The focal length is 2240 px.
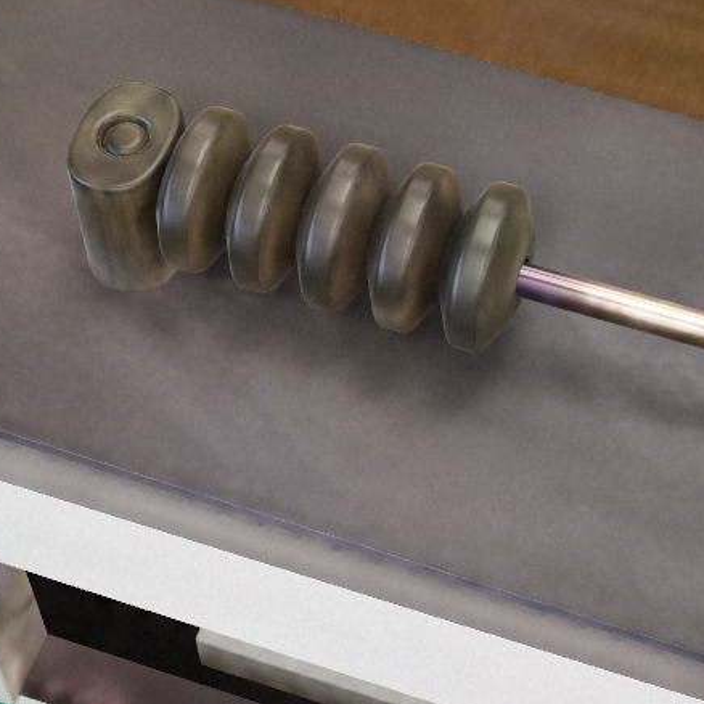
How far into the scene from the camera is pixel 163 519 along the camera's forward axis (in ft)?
1.314

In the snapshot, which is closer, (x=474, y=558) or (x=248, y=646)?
(x=474, y=558)

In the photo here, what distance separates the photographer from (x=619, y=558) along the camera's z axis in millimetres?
389

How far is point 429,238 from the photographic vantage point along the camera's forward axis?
389mm

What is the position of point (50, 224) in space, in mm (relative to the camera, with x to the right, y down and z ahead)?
(-58, -25, 432)

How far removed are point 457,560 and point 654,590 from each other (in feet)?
0.114

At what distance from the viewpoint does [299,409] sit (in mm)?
408

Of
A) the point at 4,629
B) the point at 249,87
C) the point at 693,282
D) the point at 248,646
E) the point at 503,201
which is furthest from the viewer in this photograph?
the point at 248,646

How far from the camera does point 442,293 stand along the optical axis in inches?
15.40

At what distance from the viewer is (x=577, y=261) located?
0.423 meters

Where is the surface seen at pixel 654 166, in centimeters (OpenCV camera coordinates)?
(5.9, -3.6, 43.5)

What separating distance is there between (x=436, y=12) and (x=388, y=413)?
1209 millimetres

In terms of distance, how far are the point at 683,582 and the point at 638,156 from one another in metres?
0.093

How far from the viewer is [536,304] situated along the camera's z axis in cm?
41.8

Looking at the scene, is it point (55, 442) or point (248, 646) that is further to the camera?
point (248, 646)

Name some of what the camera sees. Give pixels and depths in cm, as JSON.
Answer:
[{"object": "score bead", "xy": [434, 208], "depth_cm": 38.9}]

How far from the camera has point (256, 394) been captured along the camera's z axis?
16.13 inches

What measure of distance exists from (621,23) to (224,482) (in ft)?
4.012
